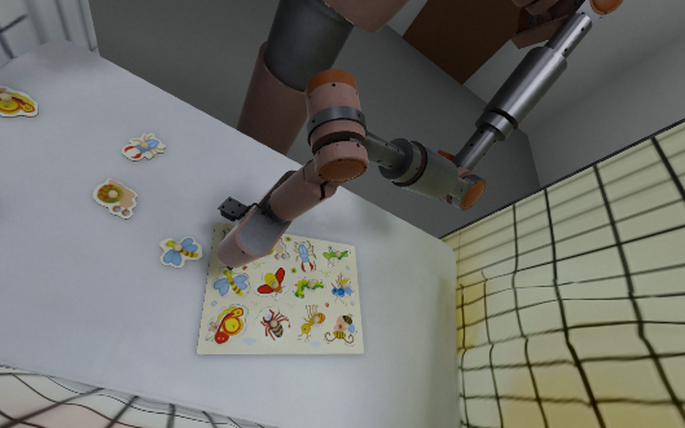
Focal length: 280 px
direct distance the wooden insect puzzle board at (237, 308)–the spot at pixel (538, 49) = 65.1 cm.
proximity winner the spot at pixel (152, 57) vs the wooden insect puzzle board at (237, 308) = The wooden insect puzzle board at (237, 308).
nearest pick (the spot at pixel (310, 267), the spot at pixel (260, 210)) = The spot at pixel (260, 210).
